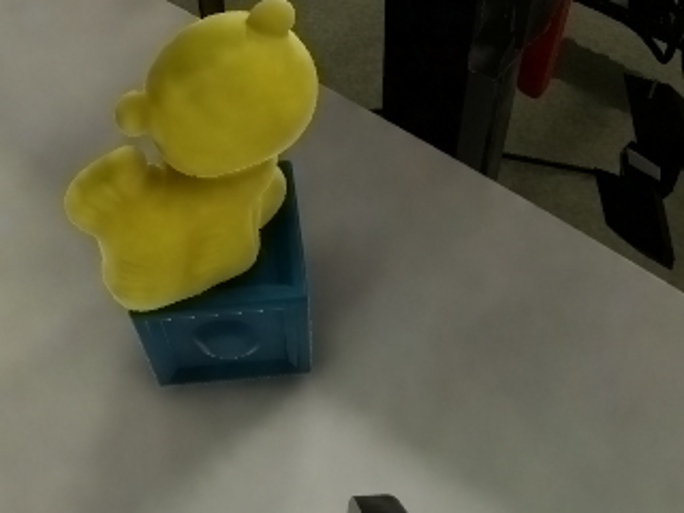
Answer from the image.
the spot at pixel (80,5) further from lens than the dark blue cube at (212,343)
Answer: yes
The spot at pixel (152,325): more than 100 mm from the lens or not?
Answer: yes
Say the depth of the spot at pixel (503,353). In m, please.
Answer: 0.299 m
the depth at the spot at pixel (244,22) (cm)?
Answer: 20.2 cm
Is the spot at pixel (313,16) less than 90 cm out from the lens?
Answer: no
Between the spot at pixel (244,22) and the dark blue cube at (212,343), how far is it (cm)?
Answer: 10.8 cm
